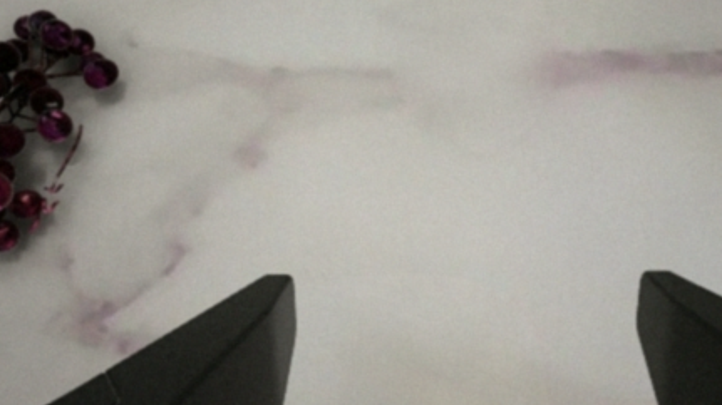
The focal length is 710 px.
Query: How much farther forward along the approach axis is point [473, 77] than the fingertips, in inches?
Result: The along-axis distance from the fingertips to point [473, 77] works out to 13.2 inches.
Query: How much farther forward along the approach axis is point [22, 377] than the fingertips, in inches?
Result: The along-axis distance from the fingertips to point [22, 377] works out to 8.0 inches.
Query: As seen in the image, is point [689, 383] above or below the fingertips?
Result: Point [689, 383] appears below the fingertips in the image.
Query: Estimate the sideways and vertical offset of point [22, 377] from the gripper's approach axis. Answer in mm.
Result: Aligning the claw with point [22, 377] in gripper coordinates takes 202 millimetres to the left and 154 millimetres down.
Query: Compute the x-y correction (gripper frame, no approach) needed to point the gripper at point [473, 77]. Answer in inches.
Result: Aligning the claw with point [473, 77] in the gripper's frame takes 0.8 inches to the right and 1.5 inches down.
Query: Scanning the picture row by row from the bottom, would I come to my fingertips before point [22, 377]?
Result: No.
